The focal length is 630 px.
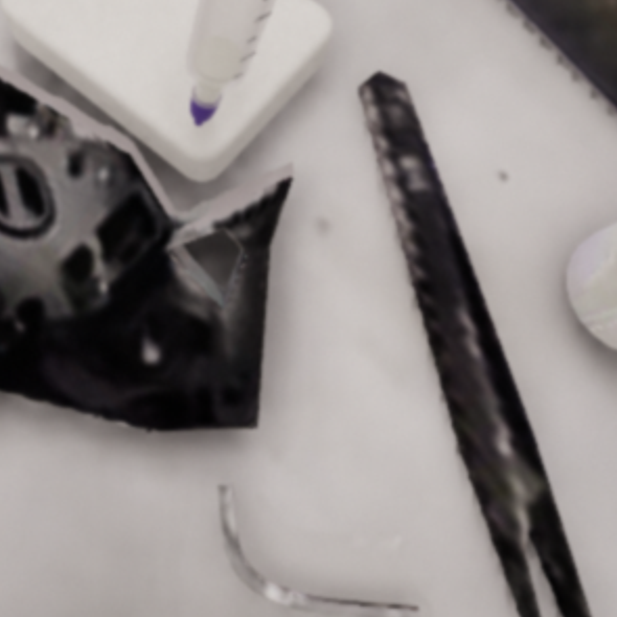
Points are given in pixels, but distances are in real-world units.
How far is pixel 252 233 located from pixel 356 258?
3.2cm

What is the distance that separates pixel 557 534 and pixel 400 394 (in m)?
0.036

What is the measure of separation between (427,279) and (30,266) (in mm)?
83

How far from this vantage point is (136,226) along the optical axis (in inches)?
4.58

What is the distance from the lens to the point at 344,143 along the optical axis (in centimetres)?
14.9

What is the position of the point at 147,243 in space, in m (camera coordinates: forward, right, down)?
(0.116, -0.031, -0.013)

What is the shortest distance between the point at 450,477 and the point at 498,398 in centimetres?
1.9

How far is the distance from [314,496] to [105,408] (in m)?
0.047

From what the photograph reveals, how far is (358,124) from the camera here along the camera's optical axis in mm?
150

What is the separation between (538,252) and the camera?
0.152 meters

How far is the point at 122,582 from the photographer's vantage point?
12.5cm

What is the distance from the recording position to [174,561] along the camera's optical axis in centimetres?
12.7

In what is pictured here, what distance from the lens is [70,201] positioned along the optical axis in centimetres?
11.3

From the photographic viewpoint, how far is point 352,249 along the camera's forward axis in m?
0.144

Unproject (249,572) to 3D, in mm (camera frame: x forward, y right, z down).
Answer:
(126, -13, 48)

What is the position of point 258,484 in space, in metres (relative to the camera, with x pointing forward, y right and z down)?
(0.132, -0.012, 0.034)

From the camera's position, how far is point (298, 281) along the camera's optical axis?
14.1 centimetres
